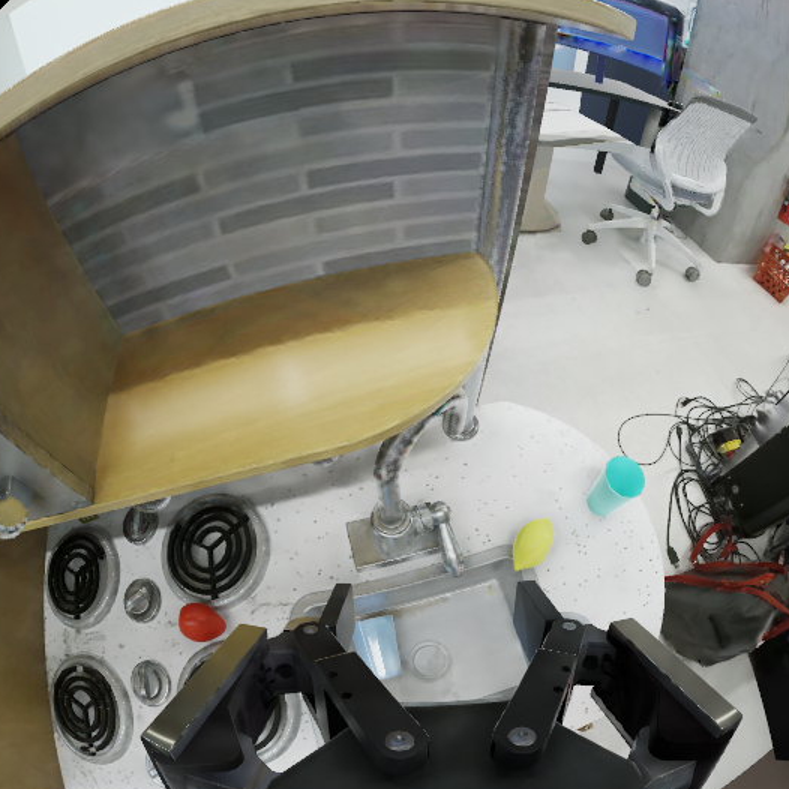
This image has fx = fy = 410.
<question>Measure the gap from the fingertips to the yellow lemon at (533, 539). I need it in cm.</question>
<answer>Around 23.6cm.</answer>
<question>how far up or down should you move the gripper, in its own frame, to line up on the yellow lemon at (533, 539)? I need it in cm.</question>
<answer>4.5cm down.</answer>
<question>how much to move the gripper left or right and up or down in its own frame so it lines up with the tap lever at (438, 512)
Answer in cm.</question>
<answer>1.7cm right / 1.6cm down.</answer>
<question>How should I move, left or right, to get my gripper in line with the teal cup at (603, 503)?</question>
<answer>Right.</answer>
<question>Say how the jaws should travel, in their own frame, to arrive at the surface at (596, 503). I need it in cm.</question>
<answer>19.1cm right / 2.1cm down / 23.8cm forward.</answer>
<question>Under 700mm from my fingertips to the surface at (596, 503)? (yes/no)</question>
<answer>Yes.</answer>
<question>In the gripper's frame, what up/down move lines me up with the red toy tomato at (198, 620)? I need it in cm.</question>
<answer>11.8cm down.</answer>
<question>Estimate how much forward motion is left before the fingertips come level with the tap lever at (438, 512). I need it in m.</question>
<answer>Around 0.205m.</answer>
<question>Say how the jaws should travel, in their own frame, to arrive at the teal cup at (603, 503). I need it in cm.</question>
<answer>19.3cm right / 1.8cm down / 22.5cm forward.</answer>
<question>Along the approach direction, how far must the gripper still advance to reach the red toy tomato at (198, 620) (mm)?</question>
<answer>Around 153mm.</answer>
